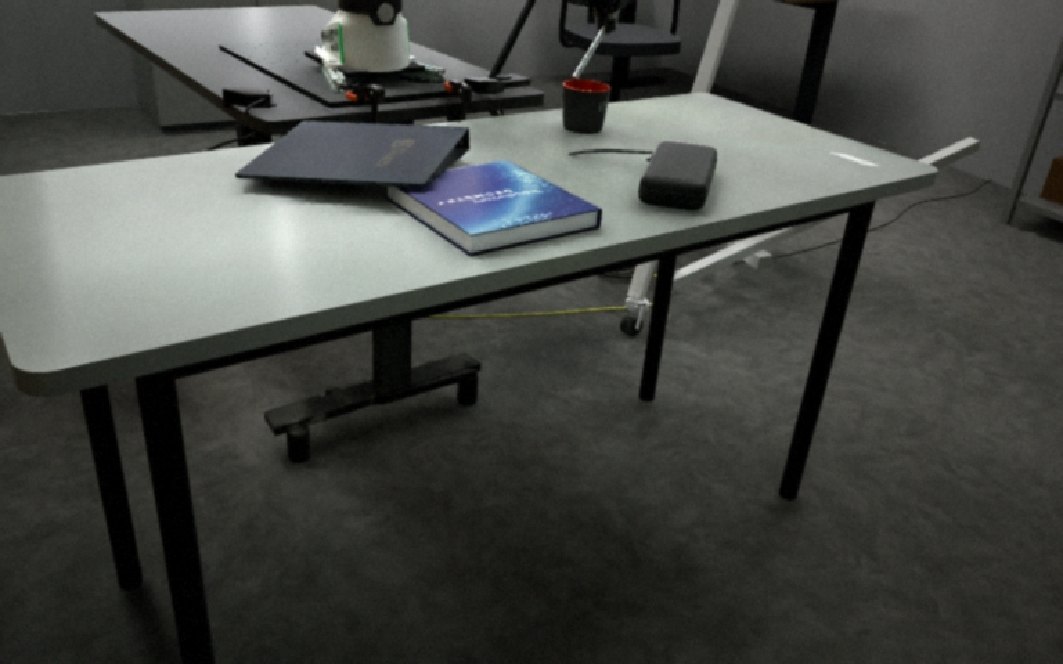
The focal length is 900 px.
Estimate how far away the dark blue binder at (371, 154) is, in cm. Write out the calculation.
True size ≈ 29.6 cm
Edges: (266, 150), (459, 158)
Apparent size = sqrt((459 - 266)^2 + (158 - 150)^2) = 193 px
Depth = focal length * true size / apparent size = 900 * 29.6 / 193 = 138.0 cm
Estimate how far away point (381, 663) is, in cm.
148.3
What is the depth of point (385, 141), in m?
1.403
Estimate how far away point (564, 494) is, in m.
1.902
